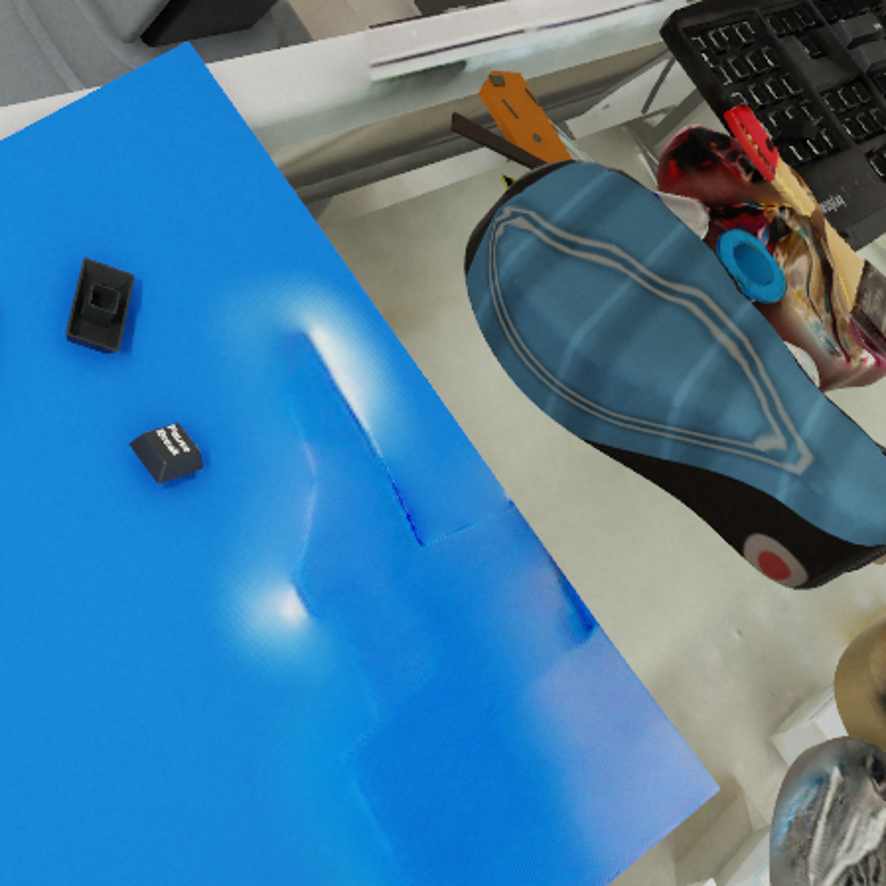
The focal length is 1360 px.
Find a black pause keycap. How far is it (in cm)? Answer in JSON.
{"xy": [174, 448], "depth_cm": 42.9}
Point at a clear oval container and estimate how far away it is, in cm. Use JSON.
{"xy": [851, 812], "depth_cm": 50.9}
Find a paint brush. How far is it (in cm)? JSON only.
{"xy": [885, 306], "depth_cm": 70.1}
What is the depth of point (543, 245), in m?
0.54
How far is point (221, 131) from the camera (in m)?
0.52
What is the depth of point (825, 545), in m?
0.53
